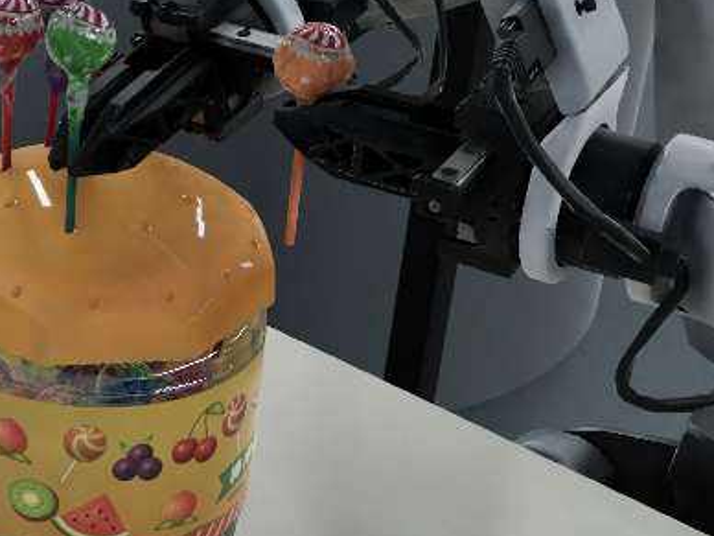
What's the z-distance of the green lollipop seen at (x=70, y=32) from the camera? Round it.
75cm
distance the green lollipop seen at (x=70, y=32) and the orange lollipop seen at (x=306, y=65)
Round it.
9cm
Using depth, how far is the spot at pixel (x=414, y=483) from the spot at pixel (x=276, y=286)? Round it.
140cm
